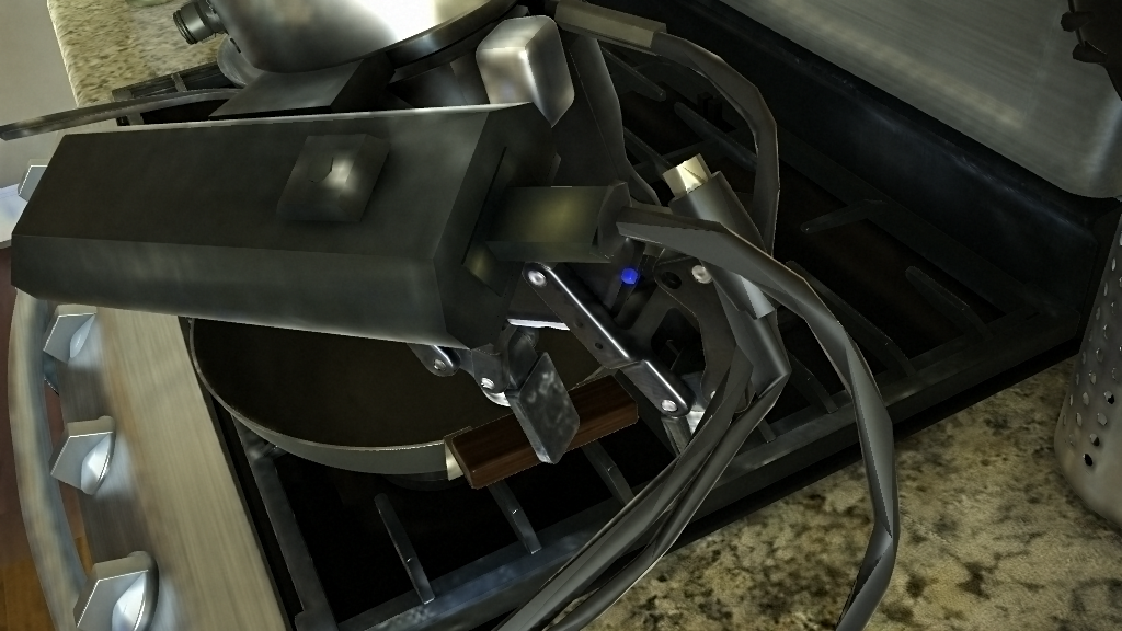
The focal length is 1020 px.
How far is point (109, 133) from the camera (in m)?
0.224
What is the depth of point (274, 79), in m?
0.229
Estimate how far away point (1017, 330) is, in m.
0.620
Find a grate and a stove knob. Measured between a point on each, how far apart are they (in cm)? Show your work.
Grate: at (1017, 339), depth ≈ 61.4 cm
Stove knob: at (86, 451), depth ≈ 63.1 cm
Gap across the image ≈ 57.4 cm
Depth gap = 63.1 − 61.4 = 1.7 cm
Distance = √(gap across the image² + depth gap²) = √(57.4² + 1.7²) = 57.4 cm
